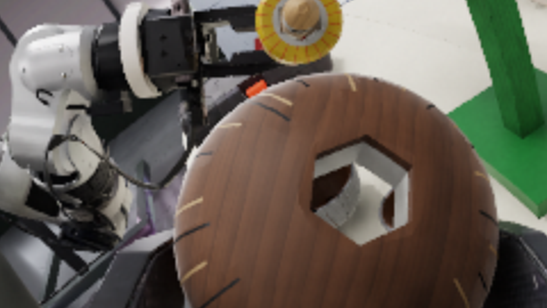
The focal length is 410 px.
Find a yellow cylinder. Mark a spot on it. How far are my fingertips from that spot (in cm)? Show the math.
Where the fingertips would meet: at (329, 234), depth ≈ 10.4 cm
Yellow cylinder: at (290, 51), depth ≈ 15.9 cm
Ahead = object depth − fingertip depth = 15.9 − 10.4 = 5.5 cm
Right of the fingertips ≈ -1.1 cm
Down from the fingertips ≈ -6.5 cm
Distance = √(ahead² + right² + down²) = √(5.5² + (-1.1)² + (-6.5)²) = 8.6 cm
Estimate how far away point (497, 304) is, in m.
0.081
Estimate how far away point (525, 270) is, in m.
0.071
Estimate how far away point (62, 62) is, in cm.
22.9
